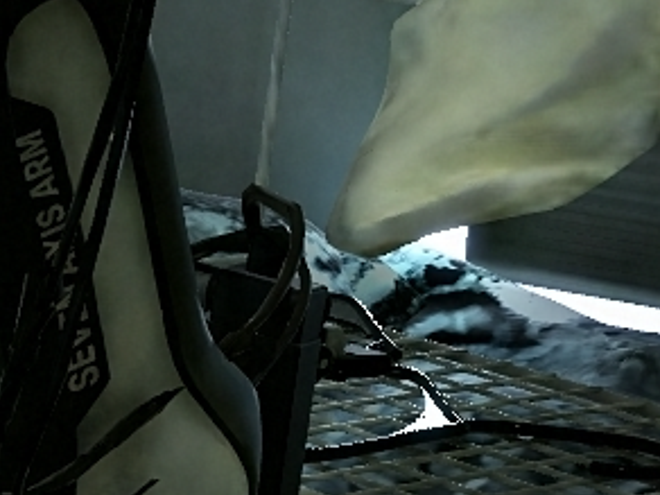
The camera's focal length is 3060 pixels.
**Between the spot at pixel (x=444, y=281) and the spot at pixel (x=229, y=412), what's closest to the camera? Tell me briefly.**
The spot at pixel (x=229, y=412) sits closer.

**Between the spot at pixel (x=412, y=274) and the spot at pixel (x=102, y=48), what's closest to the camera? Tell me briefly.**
The spot at pixel (x=102, y=48) sits closer.

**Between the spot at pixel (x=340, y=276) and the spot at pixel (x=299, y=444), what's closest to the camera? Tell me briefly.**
The spot at pixel (x=299, y=444) sits closer.

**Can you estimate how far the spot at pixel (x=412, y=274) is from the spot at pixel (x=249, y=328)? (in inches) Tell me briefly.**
I'd say 54.5 inches.

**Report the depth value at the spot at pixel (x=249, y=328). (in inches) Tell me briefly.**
Close to 32.2 inches.

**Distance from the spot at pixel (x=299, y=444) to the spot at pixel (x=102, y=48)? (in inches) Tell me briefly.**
Straight line: 9.9 inches.

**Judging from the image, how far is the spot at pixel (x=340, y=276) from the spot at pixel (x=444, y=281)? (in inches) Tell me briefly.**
Estimated: 8.0 inches.

